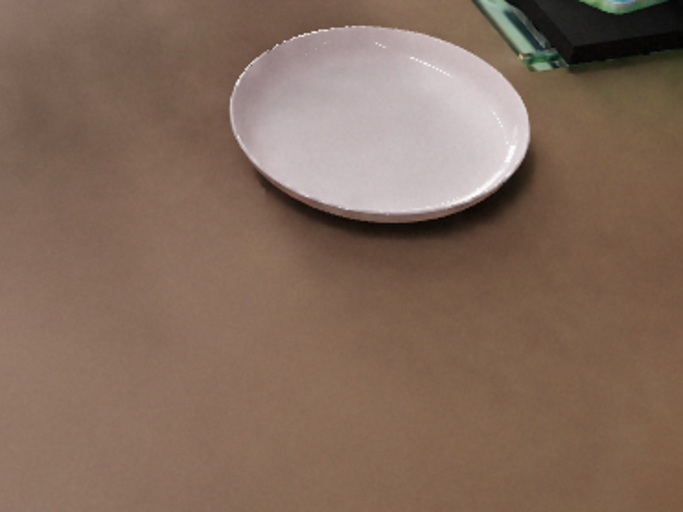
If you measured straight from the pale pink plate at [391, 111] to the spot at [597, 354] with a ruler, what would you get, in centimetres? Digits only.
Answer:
22.1
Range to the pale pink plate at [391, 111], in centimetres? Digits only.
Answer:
58.7
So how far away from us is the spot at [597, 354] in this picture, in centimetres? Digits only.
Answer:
45.5
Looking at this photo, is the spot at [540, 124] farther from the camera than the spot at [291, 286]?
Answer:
Yes.
